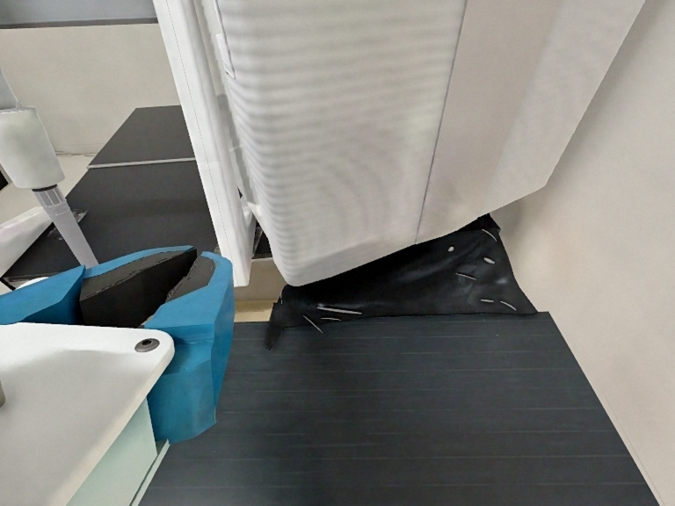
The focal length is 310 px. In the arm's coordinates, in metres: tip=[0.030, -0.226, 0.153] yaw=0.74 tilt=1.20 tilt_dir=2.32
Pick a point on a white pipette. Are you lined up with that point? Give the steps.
White pipette: at (22, 142)
Where the gripper would land if lowered straight down: (249, 364)
Error right in the image ≈ -0.155 m
Error up in the image ≈ 0.087 m
Image right, in the arm's axes = (cos(yaw), sin(yaw)) = (cos(0.74), sin(0.74)) = (0.738, 0.674)
Image up, in the arm's axes = (-sin(yaw), cos(yaw)) = (-0.674, 0.738)
Move = error right × image right + error up × image up = -0.155 × (0.738, 0.674) + 0.087 × (-0.674, 0.738) = (-0.173, -0.040) m
Goal = tip + move = (0.030, -0.226) + (-0.173, -0.040) = (-0.143, -0.266) m
Distance to move = √((-0.173)² + (-0.040)²) = 0.178 m
Lined up (within 0.02 m)? 0.178 ≥ 0.02, so no
